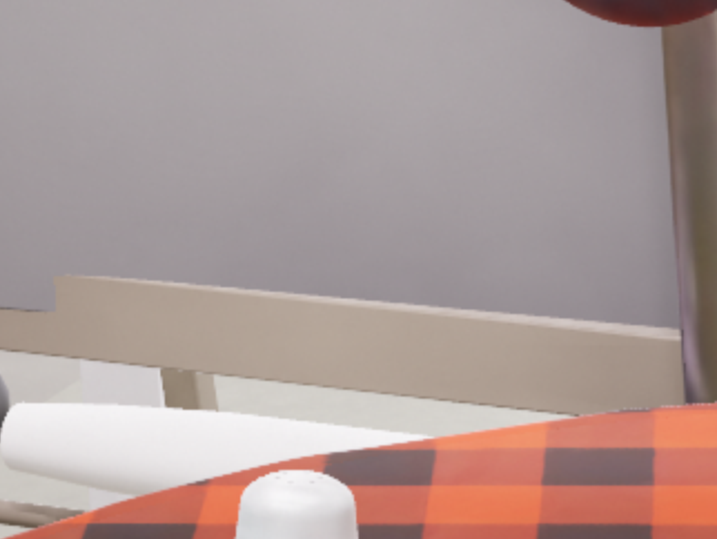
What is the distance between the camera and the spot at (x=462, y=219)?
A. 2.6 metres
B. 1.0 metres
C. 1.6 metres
A.
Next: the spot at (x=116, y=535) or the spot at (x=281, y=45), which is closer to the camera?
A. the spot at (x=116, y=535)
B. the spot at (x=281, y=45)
A.
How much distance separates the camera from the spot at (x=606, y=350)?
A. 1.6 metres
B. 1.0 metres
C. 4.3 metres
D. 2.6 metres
D.
